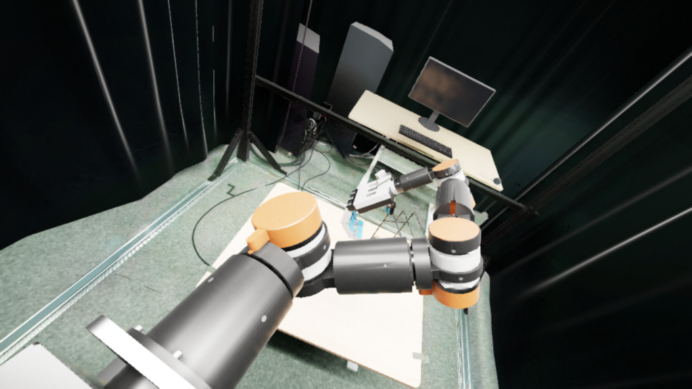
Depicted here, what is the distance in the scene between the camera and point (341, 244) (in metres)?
0.503

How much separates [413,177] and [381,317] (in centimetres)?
56.9

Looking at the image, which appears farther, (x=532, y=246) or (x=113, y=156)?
(x=532, y=246)

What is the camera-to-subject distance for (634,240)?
1.293 m

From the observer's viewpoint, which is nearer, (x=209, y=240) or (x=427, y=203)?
(x=209, y=240)

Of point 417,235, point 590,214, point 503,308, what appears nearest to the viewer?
point 590,214

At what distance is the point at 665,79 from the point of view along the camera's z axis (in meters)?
1.203

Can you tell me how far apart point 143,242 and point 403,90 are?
2319mm

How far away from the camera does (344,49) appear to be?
2169mm

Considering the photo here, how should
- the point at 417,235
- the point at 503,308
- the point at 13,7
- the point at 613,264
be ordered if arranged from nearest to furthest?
1. the point at 13,7
2. the point at 613,264
3. the point at 503,308
4. the point at 417,235

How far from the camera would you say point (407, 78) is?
2303mm

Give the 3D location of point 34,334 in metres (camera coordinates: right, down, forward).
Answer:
(-1.282, 0.576, 1.035)

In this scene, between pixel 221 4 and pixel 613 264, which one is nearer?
pixel 613 264

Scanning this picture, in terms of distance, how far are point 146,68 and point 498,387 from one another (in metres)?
2.681

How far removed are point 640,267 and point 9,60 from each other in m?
2.795

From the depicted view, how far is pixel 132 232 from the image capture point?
144.7 cm

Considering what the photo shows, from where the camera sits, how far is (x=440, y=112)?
1.984 meters

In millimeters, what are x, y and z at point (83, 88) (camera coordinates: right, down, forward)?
(-1126, -454, 1081)

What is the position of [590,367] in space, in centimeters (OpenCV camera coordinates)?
(117.6, 83.1, 121.2)

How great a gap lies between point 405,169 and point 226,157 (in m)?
1.536

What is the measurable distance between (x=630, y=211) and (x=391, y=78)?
1.881m

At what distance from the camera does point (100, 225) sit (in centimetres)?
141.5

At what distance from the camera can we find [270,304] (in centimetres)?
35.7
